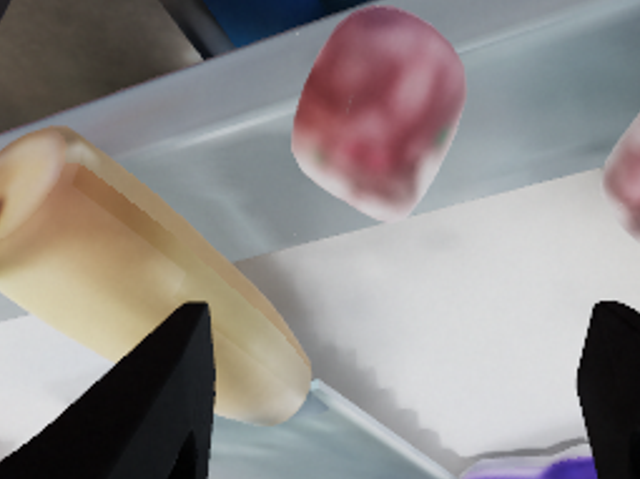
The meat scrap seen at (x=407, y=86) is approximately 2.9 cm in width.
